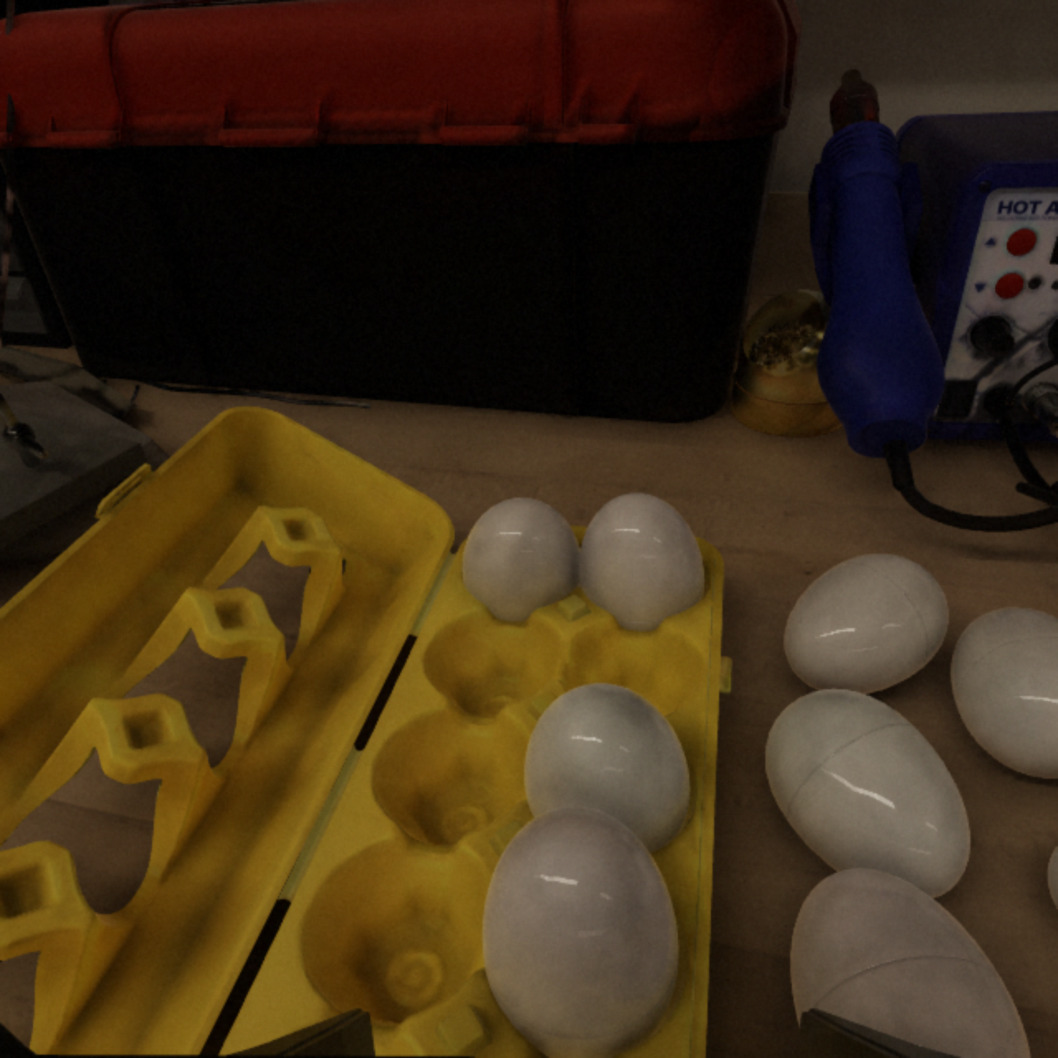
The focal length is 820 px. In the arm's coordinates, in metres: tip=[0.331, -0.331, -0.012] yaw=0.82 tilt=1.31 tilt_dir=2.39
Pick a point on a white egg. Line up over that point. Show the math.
White egg: pixel (569, 951)
Spot straight below the gripper: below the picture
Error right in the picture: about -0.002 m
Error up in the picture: about 0.021 m
Picture right, in the arm's axes = (cos(yaw), sin(yaw)) = (cos(0.82), sin(0.82)) = (0.682, 0.731)
Picture up, in the arm's axes = (-sin(yaw), cos(yaw)) = (-0.731, 0.682)
Move = error right * picture right + error up * picture up = -0.002 * (0.682, 0.731) + 0.021 * (-0.731, 0.682) = (-0.017, 0.013) m
Goal = tip + move = (0.331, -0.331) + (-0.017, 0.013) = (0.314, -0.318) m
Distance to move = sqrt((-0.017)^2 + 0.013^2) = 0.021 m
Already lined up (within 0.02 m)? 0.021 >= 0.02, so no
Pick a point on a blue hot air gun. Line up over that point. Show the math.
Blue hot air gun: pixel (875, 364)
Spot straight below the gripper: below the picture
Error right in the picture: about 0.131 m
Error up in the picture: about 0.262 m
Picture right, in the arm's axes = (cos(yaw), sin(yaw)) = (cos(0.82), sin(0.82)) = (0.682, 0.731)
Picture up, in the arm's axes = (-sin(yaw), cos(yaw)) = (-0.731, 0.682)
Move = error right * picture right + error up * picture up = 0.131 * (0.682, 0.731) + 0.262 * (-0.731, 0.682) = (-0.102, 0.274) m
Goal = tip + move = (0.331, -0.331) + (-0.102, 0.274) = (0.229, -0.057) m
Distance to move = sqrt((-0.102)^2 + 0.274^2) = 0.292 m
Already lined up (within 0.02 m)? 0.292 >= 0.02, so no
